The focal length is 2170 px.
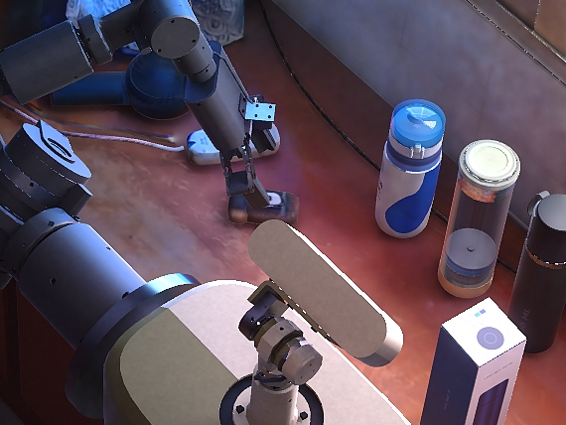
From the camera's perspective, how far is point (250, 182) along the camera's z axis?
2603 mm

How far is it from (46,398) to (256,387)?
137.1 cm

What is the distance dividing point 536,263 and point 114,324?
0.70 m

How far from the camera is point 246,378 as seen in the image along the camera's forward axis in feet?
6.31

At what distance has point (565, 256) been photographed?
2.50m

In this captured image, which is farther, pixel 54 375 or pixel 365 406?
pixel 54 375

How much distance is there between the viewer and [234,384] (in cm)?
191.9

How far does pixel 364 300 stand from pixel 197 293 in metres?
0.25

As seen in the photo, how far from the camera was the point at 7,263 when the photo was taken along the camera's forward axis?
2099mm

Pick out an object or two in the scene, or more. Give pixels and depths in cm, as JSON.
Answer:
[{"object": "black flask", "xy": [547, 299], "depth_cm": 255.9}, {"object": "white bottle", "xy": [412, 164], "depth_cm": 263.1}, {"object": "clear bottle", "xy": [473, 208], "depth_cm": 256.0}]

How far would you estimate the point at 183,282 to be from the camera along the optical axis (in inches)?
79.40

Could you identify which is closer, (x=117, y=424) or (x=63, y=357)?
(x=117, y=424)

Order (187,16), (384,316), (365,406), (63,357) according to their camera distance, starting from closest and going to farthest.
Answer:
(384,316)
(365,406)
(187,16)
(63,357)

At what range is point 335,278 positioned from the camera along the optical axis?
70.28 inches

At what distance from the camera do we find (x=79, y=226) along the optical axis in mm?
2088

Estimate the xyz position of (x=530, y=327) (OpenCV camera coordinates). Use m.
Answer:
(0.298, 0.138, 2.604)

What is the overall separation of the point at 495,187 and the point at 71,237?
0.64 metres

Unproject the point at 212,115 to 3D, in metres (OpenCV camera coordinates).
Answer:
(-0.082, -0.114, 2.547)
